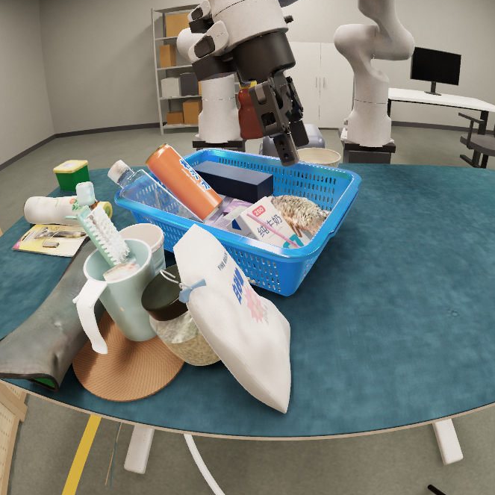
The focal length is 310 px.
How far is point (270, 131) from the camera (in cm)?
33.7
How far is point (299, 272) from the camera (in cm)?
36.7
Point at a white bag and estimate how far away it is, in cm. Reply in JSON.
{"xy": [204, 276], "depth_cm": 23.5}
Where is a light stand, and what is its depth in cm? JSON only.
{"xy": [435, 490], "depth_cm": 54.7}
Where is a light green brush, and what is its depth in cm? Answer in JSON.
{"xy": [92, 222], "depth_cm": 28.1}
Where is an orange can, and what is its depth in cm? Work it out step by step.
Location: (163, 157)
Edges: (153, 151), (214, 213)
Apparent span = sqrt((214 - 153)^2 + (213 - 151)^2) = 87 px
Physical span: about 14.6 cm
Depth = focal length * physical span / apparent span = 310 * 14.6 / 87 = 52.0 cm
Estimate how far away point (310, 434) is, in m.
0.24
